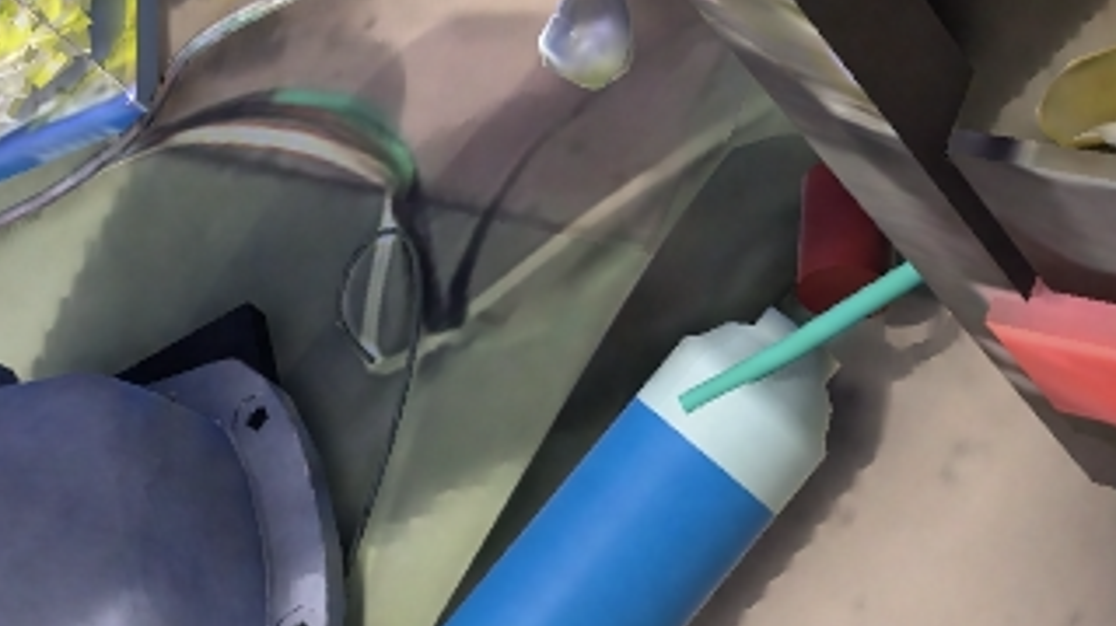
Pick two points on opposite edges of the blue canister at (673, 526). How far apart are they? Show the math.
True size ≈ 5.2 cm
Edges: (584, 454), (730, 572)
Size in the image = √((730 − 584)² + (572 − 454)²) = 188 px
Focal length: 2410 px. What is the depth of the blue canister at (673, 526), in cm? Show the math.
Depth = focal length × true size ÷ size in the image = 2410 × 5.2 ÷ 188 = 66.7 cm
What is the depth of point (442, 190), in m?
0.81
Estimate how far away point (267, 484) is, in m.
0.76
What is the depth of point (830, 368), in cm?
68.1
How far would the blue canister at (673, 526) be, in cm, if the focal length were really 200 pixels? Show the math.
Depth = focal length × true size ÷ size in the image = 200 × 5.2 ÷ 188 = 5.5 cm
